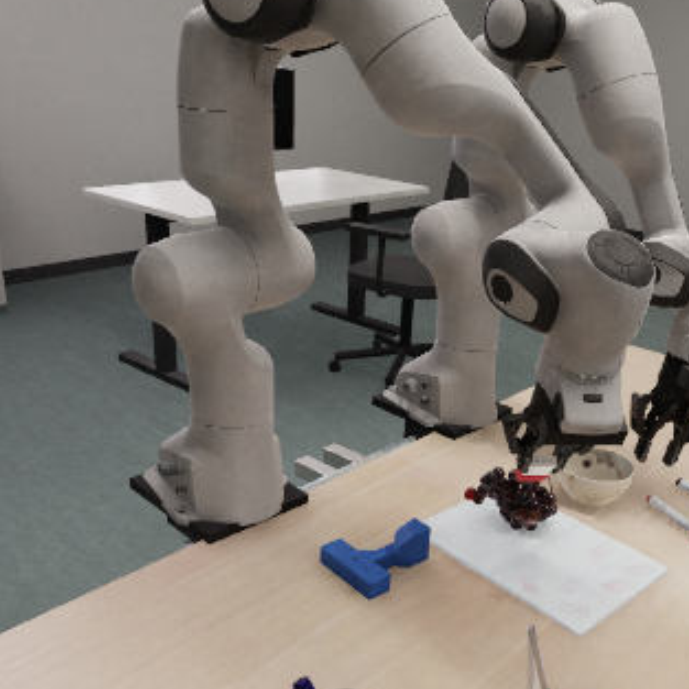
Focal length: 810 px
[request] Depth comparison between the blue toy located at 368,580 and the point at 478,241: which is farther?
[reply] The point at 478,241
[request] Find the depth of the dark purple grapes located at 509,500. I need it in centimeters.
[reply] 111.2 cm
[request] How far apart, point to point, are the point at 571,29 and the blue toy located at 368,580? I need it in centimeters.
[reply] 78.3 cm
[request] Estimate depth: the white paper located at 558,551. I need it in centimeters.
[reply] 106.4 cm
[request] Which of these is closer to the viewer: the point at 533,148 or the point at 571,29?
[reply] The point at 533,148
[request] Which of the point at 599,27 and the point at 166,263 is at the greater distance from the camera?
[reply] The point at 599,27
[request] Checking: how far is the point at 234,69 from my camera right now? I need it in centimeters.
[reply] 92.8 cm
[request] Distance of the point at 370,16 from the lens? I need it in centimeters.
[reply] 82.3 cm
